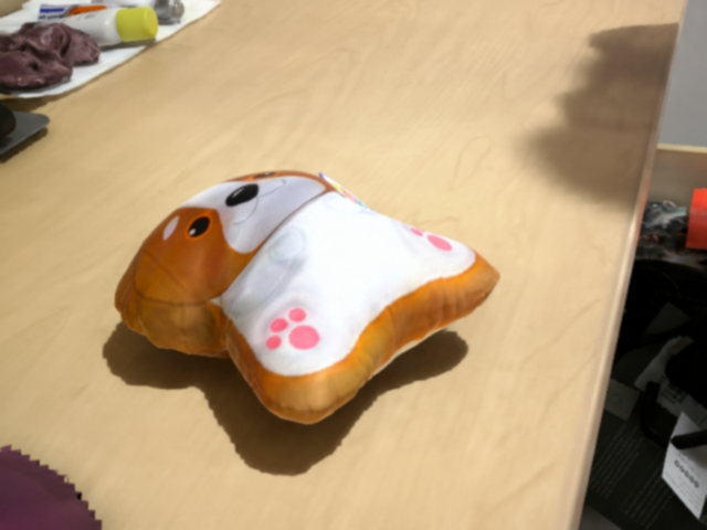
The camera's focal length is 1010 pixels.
(1) need distance the white squeeze tube at pixel x=112, y=25 to the mauve scrunchie at pixel x=28, y=56
Solution: 3.3 inches.
(2) What's nearer the camera in this picture, the white squeeze tube at pixel x=112, y=25 or the surface at x=702, y=351?
Solution: The surface at x=702, y=351.
(3) Range to the mauve scrunchie at pixel x=28, y=56?
Solution: 27.0 inches.
(4) The surface at x=282, y=367 is how far from the camera?
Solution: 12.5 inches.
(5) Which one's nearer, the surface at x=597, y=296 or the surface at x=452, y=74?
Solution: The surface at x=597, y=296.
(6) Camera distance of the surface at x=329, y=155?
Solution: 22.2 inches.
